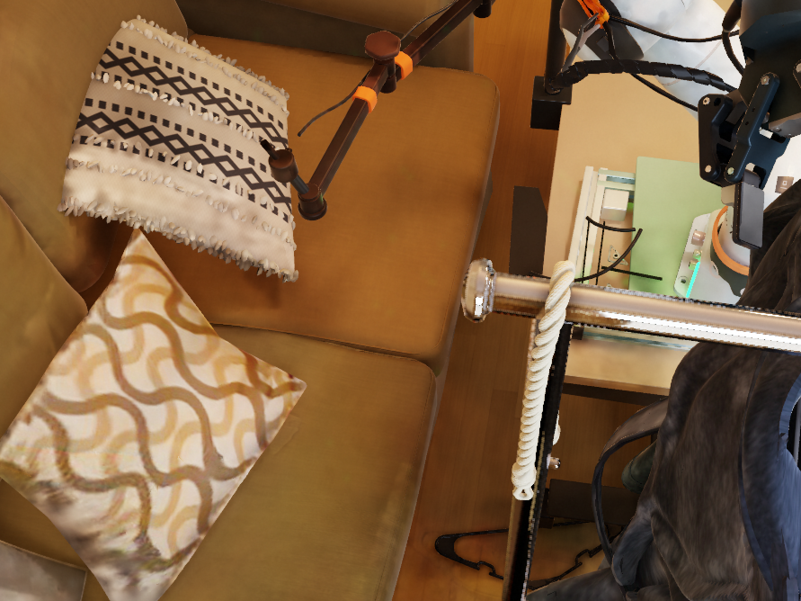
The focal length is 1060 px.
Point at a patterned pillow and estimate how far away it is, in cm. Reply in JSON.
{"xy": [148, 420], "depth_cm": 157.1}
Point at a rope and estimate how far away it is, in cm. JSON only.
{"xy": [556, 300], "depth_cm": 54.6}
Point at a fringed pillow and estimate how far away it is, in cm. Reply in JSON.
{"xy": [189, 119], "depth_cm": 189.3}
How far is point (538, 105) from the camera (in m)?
1.876
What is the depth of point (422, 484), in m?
2.254
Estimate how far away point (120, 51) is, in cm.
191.7
